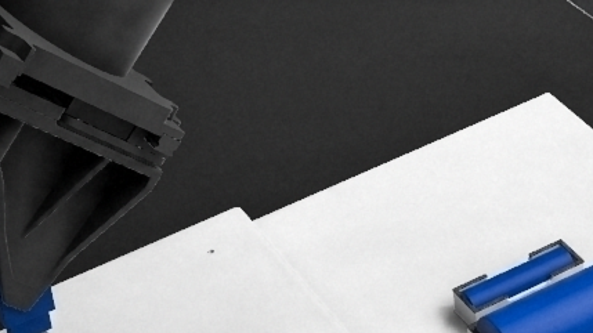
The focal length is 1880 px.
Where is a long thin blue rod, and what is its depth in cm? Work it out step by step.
Position in the image: (535, 270)
Edges: (468, 302), (570, 256)
Size in the image = sqrt((570 - 468)^2 + (302 - 256)^2) = 112 px
Physical size: about 5.0 cm
Depth = focal length * physical size / size in the image = 1880 * 5.0 / 112 = 83.9 cm
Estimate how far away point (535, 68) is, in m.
0.935
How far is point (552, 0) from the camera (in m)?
0.978
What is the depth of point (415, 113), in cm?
92.0
